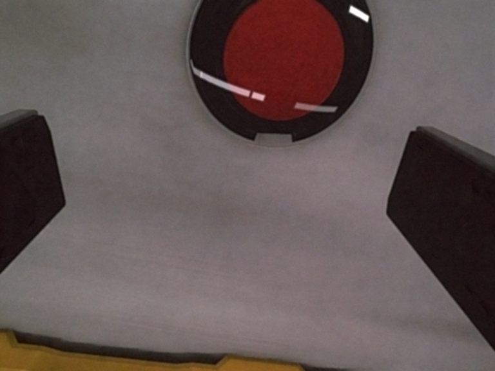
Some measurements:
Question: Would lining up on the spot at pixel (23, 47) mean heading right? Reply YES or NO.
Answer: NO

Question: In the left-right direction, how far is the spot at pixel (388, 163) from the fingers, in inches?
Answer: My estimate is 2.6 in to the right.

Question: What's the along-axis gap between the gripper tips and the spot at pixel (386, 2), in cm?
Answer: Close to 4.2 cm.

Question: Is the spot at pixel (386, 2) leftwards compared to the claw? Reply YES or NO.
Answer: NO

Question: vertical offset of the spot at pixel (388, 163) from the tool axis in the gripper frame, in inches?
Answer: The up/down offset of the spot at pixel (388, 163) from the tool axis, in gripper coordinates, is 0.8 in down.

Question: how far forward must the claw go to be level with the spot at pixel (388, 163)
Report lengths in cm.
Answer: Around 4.8 cm to go.

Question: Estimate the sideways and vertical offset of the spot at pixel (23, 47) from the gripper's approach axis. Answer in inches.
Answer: Move 2.8 in to the left and 1.0 in up.

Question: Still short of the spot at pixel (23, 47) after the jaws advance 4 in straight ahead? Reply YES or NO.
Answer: NO

